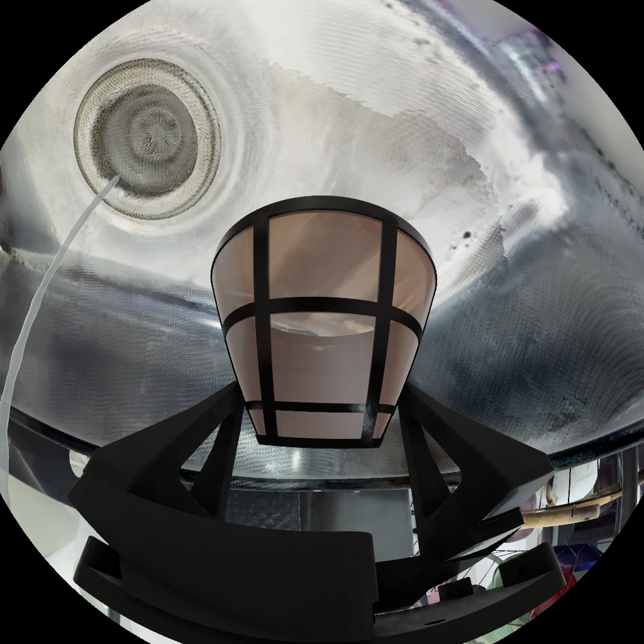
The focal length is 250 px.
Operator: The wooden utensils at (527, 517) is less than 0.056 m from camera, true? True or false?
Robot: false
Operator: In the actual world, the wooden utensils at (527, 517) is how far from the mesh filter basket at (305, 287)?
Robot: approximately 0.300 m
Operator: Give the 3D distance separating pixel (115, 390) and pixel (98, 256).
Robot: approximately 0.129 m
